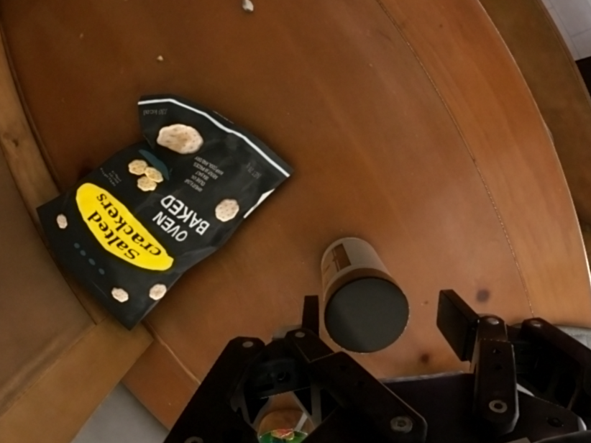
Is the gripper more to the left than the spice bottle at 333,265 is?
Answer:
nope
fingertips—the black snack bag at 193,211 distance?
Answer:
13.0 centimetres
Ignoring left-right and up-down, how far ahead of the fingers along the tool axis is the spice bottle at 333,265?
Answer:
3.1 centimetres
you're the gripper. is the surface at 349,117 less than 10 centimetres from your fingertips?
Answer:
nope
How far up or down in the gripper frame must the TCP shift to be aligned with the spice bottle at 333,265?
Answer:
1.2 centimetres up
